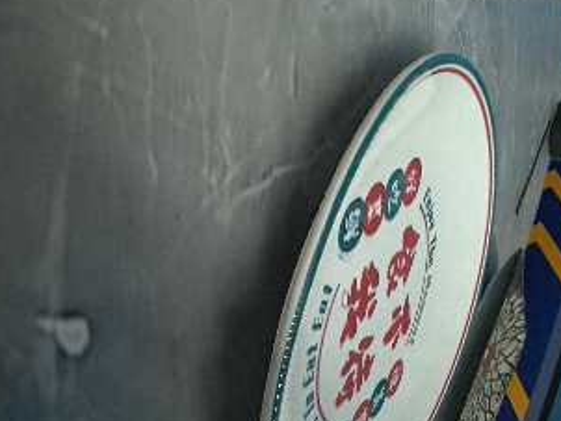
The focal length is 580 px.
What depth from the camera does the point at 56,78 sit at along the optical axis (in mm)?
93

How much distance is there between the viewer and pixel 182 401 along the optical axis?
14.0 cm

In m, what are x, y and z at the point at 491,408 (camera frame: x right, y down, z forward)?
(0.190, 0.175, 0.473)

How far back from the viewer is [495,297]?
34.6 cm

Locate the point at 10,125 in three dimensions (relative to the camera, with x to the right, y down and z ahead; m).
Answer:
(-0.044, -0.014, 0.087)

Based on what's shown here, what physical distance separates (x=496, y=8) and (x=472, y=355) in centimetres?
20.8

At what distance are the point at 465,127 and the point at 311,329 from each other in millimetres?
117

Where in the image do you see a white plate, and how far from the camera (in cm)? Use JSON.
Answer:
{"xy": [329, 373], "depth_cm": 19.3}

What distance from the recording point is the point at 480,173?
0.859ft

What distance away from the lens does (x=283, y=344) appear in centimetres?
12.9

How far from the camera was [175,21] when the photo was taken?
0.113 m

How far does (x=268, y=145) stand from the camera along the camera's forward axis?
0.489ft

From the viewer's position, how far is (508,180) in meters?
0.418

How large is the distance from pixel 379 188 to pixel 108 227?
0.109 meters
